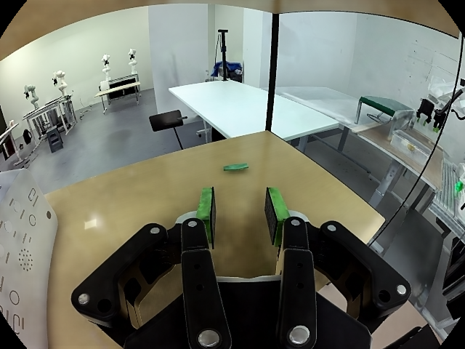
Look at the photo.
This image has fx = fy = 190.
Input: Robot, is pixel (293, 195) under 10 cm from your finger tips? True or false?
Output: True.
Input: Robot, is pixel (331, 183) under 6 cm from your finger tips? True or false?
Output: False.
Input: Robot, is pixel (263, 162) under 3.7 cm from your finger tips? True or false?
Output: False.
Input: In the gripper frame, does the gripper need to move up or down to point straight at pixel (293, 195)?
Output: Down.
